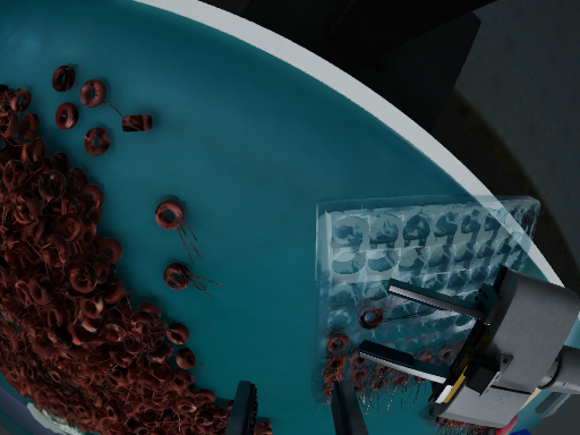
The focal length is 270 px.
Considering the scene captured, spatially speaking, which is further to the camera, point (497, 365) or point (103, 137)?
point (103, 137)

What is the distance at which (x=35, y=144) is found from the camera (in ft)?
0.52

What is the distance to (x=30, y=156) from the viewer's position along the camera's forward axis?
15.5 centimetres

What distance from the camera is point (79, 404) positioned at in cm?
27.9

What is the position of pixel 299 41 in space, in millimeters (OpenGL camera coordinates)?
(23, 414, -535)

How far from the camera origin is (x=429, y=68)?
1.847 ft

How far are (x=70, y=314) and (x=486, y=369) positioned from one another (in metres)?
0.36

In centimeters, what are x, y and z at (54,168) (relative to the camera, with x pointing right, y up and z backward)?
(-23.4, 4.9, -19.0)

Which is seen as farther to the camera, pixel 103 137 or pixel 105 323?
pixel 105 323

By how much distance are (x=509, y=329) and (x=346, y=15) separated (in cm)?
58.5

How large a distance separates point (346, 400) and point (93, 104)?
0.28 metres

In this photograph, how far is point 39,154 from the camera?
0.535 feet

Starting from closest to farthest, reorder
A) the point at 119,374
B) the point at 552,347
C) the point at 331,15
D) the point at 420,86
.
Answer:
1. the point at 552,347
2. the point at 119,374
3. the point at 331,15
4. the point at 420,86

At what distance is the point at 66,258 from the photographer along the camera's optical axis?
6.44 inches

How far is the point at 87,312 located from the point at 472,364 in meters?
0.33

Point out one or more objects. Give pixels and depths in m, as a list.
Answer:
- copper coil (175, 222): 0.215 m

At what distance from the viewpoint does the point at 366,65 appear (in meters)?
0.56

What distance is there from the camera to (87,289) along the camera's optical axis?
177 mm
